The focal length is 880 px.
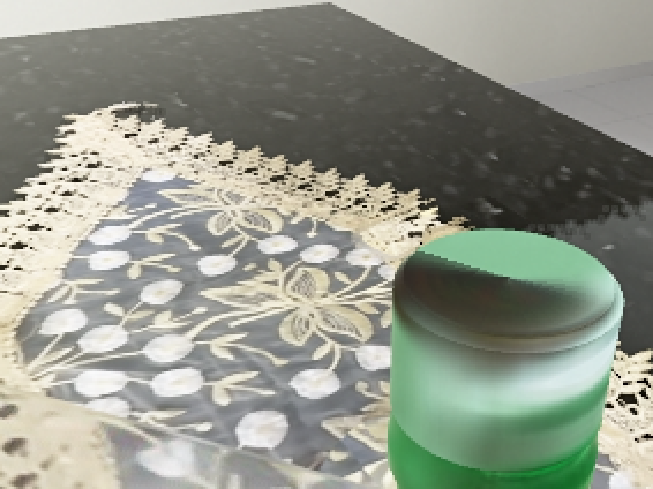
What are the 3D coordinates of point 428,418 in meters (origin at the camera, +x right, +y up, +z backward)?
(0.014, -0.023, -0.117)

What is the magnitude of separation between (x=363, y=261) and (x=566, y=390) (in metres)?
0.467

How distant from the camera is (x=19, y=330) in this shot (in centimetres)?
51.3

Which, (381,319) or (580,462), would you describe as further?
(381,319)

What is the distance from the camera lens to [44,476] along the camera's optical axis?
1.334ft

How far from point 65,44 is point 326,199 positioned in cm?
50.6

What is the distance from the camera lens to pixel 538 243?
5.03 inches

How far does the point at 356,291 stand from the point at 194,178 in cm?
21.0

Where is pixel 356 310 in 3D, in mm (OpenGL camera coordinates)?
(18, -39, -525)

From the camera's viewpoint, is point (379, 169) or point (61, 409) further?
point (379, 169)

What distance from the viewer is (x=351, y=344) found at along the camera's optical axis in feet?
1.619

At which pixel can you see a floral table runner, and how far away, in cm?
[144, 485], 39.9 cm

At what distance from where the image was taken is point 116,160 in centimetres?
73.0

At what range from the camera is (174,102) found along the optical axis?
86.1cm

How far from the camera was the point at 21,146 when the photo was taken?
0.765 meters

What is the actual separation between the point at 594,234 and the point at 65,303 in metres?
0.355

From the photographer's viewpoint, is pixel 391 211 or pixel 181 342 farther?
pixel 391 211

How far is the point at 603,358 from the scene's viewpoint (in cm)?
11.2
